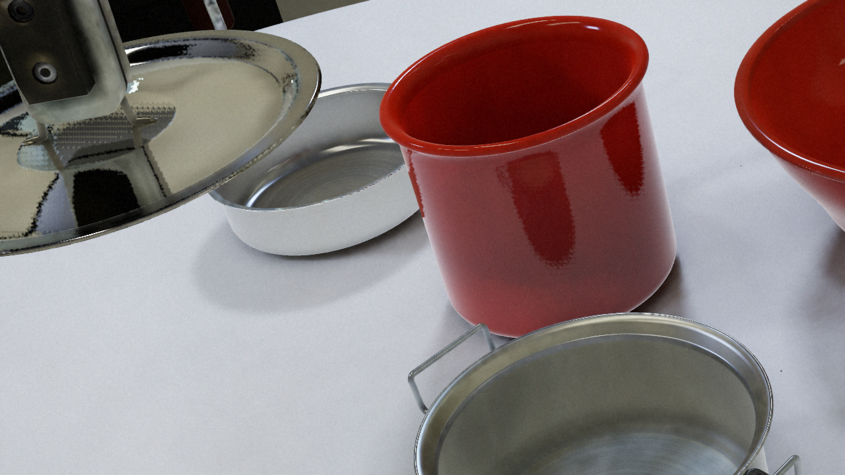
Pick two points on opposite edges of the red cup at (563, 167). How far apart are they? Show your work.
Real size ≈ 8.1 cm
Endpoints: (417, 201), (656, 147)
Apparent size = √((656 − 417)² + (201 − 147)²) = 245 px
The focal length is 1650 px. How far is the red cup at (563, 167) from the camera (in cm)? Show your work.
Distance from the camera = focal length × real size ÷ apparent size = 1650 × 8.1 ÷ 245 = 54.6 cm
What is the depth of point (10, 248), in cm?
31.6
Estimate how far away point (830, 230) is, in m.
0.571
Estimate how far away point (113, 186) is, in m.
0.334
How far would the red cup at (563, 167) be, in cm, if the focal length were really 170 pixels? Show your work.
Distance from the camera = focal length × real size ÷ apparent size = 170 × 8.1 ÷ 245 = 5.6 cm
